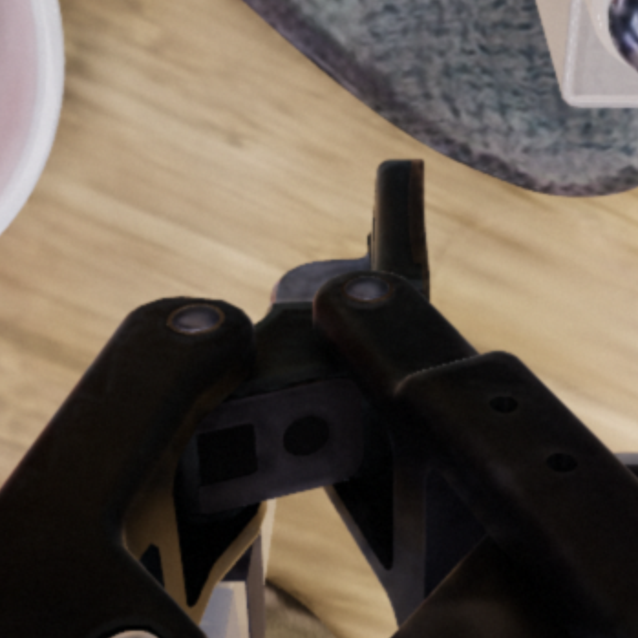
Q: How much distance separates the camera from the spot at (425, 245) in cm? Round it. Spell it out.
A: fourteen centimetres
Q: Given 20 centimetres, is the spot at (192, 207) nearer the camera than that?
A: nope
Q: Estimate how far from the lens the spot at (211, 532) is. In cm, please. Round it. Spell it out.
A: thirteen centimetres
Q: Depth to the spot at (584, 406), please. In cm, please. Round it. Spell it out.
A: thirty-five centimetres
